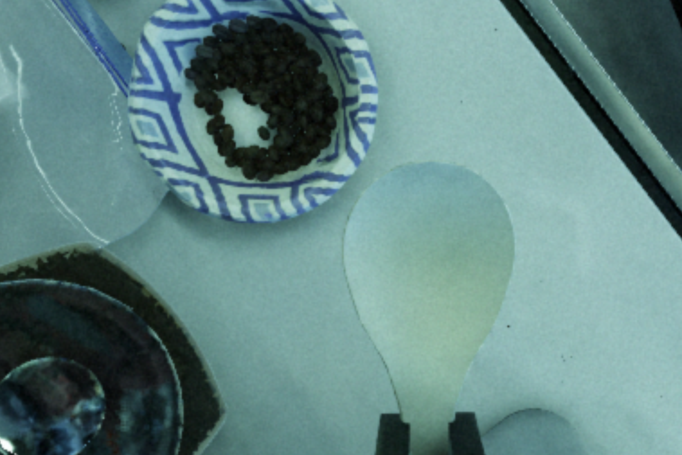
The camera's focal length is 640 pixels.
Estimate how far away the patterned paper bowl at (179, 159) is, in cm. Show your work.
Actual size ≈ 15.0 cm
Edge pixels: (128, 96), (377, 96)
Size in the image = 377 − 128 = 249 px
Distance = focal length × actual size / size in the image = 640 × 15.0 / 249 = 38.6 cm
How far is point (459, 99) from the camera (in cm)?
41.5
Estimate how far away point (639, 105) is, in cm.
125.8
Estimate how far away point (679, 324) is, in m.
0.419
